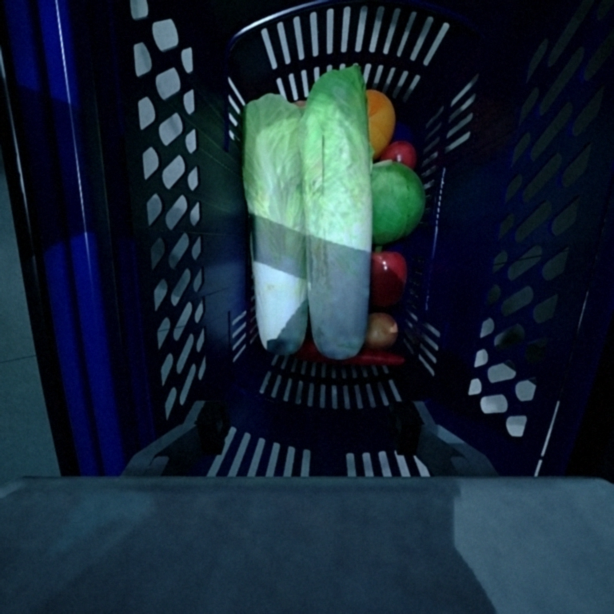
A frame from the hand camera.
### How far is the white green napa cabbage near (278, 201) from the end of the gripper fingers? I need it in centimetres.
24.5 cm

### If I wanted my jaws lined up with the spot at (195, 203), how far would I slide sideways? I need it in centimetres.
Left: 9.1 cm

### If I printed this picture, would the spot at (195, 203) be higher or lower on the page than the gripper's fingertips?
Higher

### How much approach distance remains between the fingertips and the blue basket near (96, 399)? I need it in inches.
0.8 in

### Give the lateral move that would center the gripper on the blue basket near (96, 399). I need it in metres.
Left: 0.121 m

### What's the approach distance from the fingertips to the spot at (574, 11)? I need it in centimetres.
10.6 cm

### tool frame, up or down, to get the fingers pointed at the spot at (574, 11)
Up

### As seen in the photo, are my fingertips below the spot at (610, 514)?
No

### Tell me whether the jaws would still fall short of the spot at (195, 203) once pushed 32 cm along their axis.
No

